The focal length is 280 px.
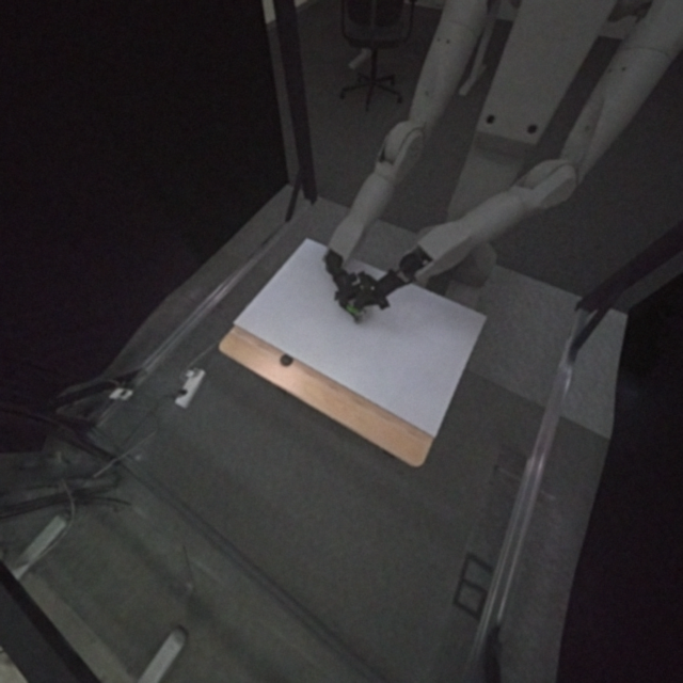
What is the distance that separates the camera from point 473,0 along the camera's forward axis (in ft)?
2.27

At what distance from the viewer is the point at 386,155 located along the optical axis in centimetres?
89.7

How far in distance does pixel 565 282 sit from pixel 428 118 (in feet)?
5.79

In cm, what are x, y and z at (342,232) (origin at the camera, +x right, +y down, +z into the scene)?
(0.2, -37.7, 96.1)

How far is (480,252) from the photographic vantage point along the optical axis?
158.3cm

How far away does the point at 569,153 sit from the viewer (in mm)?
755

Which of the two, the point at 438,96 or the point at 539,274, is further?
the point at 539,274

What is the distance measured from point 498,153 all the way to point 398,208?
1.51 metres

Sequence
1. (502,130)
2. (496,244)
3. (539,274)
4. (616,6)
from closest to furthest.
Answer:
(616,6)
(502,130)
(539,274)
(496,244)

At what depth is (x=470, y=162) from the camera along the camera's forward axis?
3.288ft

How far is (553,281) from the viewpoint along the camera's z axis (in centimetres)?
199.2

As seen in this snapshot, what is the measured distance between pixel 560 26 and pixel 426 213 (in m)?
1.74

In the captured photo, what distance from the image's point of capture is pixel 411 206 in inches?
93.33

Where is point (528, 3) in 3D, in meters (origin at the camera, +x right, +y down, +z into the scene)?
(0.426, -0.768, 0.633)

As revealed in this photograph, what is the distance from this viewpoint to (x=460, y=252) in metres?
0.77

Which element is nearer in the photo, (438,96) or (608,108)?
(608,108)

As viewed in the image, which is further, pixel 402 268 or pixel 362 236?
pixel 362 236

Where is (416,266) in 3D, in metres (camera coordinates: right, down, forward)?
(0.207, -0.207, 0.767)

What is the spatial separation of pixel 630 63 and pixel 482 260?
0.97 m

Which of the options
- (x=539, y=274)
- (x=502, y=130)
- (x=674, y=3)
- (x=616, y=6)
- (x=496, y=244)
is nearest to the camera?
(x=674, y=3)

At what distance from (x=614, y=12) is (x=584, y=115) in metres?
0.19

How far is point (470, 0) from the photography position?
69.4 cm

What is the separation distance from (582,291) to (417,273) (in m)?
1.88
